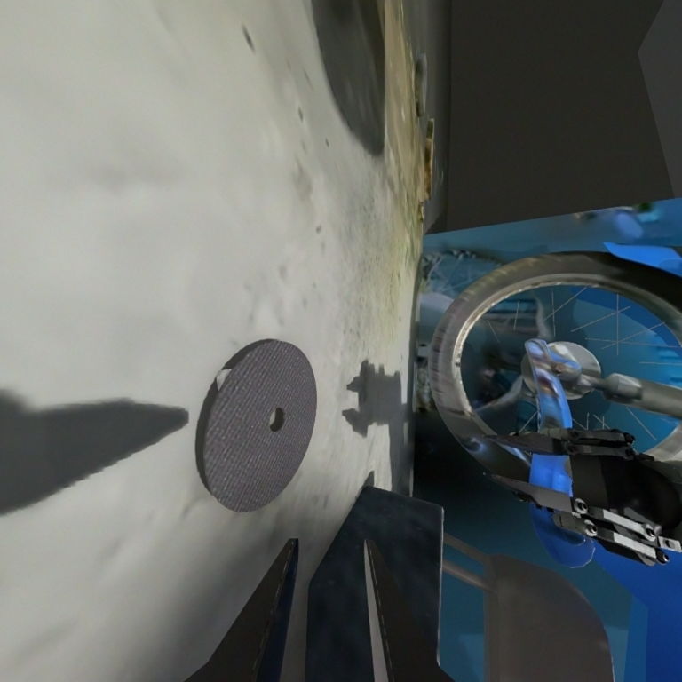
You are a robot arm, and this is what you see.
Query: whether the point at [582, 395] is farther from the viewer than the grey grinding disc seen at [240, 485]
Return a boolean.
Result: true
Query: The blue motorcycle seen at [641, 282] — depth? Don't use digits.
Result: five hundred one millimetres
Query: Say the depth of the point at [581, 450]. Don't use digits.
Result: one hundred ninety-three millimetres
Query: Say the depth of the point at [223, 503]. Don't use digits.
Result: one hundred twenty-five millimetres
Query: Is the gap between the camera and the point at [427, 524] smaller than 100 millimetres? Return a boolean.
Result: false
